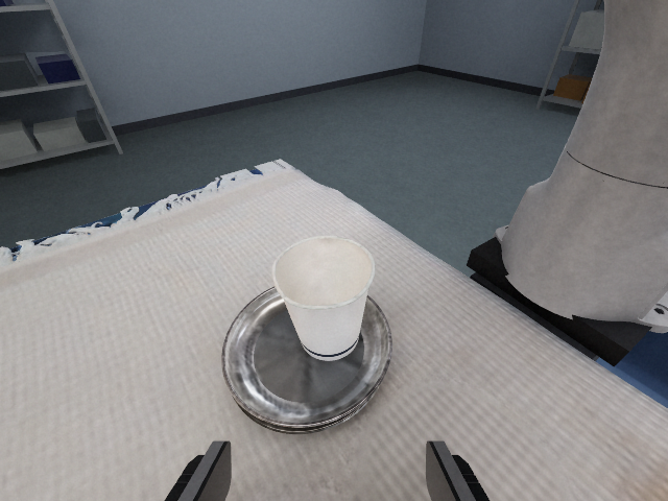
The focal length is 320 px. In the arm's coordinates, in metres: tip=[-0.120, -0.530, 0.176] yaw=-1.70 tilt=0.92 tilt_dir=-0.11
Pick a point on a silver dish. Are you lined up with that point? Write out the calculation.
Silver dish: pixel (267, 334)
Spot straight below the gripper: below the image
Offset right in the image ≈ -0.060 m
Offset up in the image ≈ 0.120 m
Image right, in the arm's axes = (cos(yaw), sin(yaw)) = (cos(-1.70), sin(-1.70)) = (-0.129, -0.992)
Image up, in the arm's axes = (-sin(yaw), cos(yaw)) = (0.992, -0.129)
Move = offset right * image right + offset up * image up = -0.060 * (-0.129, -0.992) + 0.120 * (0.992, -0.129) = (0.127, 0.044) m
Goal = tip + move = (-0.120, -0.530) + (0.127, 0.044) = (0.007, -0.486) m
Distance to move = sqrt(0.127^2 + 0.044^2) = 0.134 m
Lined up (within 0.02 m)? 0.134 >= 0.02, so no
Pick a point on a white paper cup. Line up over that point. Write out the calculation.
White paper cup: pixel (312, 279)
Spot straight below the gripper: below the image
Offset right in the image ≈ -0.018 m
Offset up in the image ≈ 0.145 m
Image right, in the arm's axes = (cos(yaw), sin(yaw)) = (cos(-1.70), sin(-1.70)) = (-0.129, -0.992)
Image up, in the arm's axes = (-sin(yaw), cos(yaw)) = (0.992, -0.129)
Move = offset right * image right + offset up * image up = -0.018 * (-0.129, -0.992) + 0.145 * (0.992, -0.129) = (0.146, -0.001) m
Goal = tip + move = (-0.120, -0.530) + (0.146, -0.001) = (0.026, -0.531) m
Distance to move = sqrt(0.146^2 + (-0.001)^2) = 0.146 m
Lined up before moving (within 0.02 m)? 0.146 >= 0.02, so no
